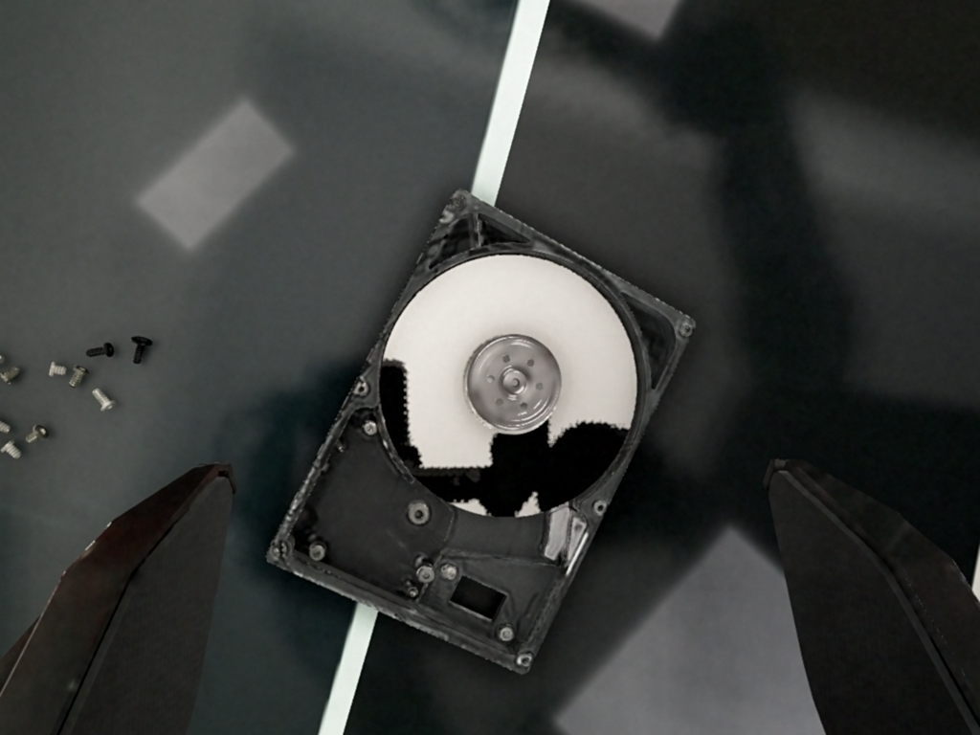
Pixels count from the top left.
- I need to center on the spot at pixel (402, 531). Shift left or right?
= left
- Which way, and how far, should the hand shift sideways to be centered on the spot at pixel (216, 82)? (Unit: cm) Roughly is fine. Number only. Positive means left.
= 7
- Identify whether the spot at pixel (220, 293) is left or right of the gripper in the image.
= left
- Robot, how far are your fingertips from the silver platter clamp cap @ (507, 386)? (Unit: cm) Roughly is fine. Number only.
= 6
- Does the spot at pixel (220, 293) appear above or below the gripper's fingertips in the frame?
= above
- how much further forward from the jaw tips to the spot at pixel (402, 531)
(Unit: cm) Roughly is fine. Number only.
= 4
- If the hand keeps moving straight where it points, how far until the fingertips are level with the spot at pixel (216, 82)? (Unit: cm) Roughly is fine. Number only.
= 10
